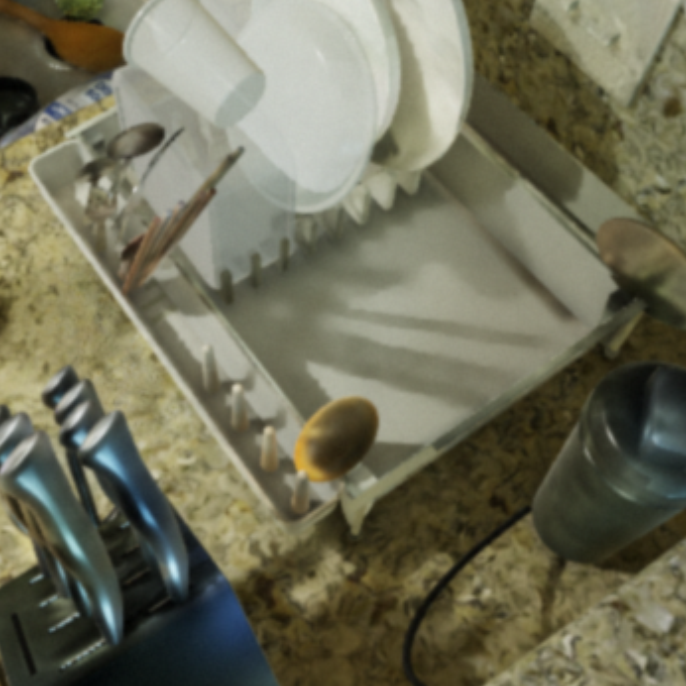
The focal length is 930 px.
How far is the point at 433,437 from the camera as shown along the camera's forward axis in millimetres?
778

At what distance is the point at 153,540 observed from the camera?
1.586ft

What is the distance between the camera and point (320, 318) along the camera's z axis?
2.695 ft

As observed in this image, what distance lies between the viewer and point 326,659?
71.0 cm

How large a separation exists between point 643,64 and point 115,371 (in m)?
0.499

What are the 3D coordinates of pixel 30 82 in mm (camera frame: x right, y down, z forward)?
(-411, -344, 1160)

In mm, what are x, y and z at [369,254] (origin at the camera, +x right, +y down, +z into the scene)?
(22, -82, 856)

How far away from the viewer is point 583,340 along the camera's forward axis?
74.5 centimetres

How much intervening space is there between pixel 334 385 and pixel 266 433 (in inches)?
5.75

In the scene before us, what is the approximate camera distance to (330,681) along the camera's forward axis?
70.4cm

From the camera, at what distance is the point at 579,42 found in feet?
2.571

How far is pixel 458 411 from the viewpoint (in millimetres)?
790

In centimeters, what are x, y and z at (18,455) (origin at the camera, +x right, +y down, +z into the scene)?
(-15.5, 5.4, 43.0)

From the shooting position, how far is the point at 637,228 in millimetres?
758
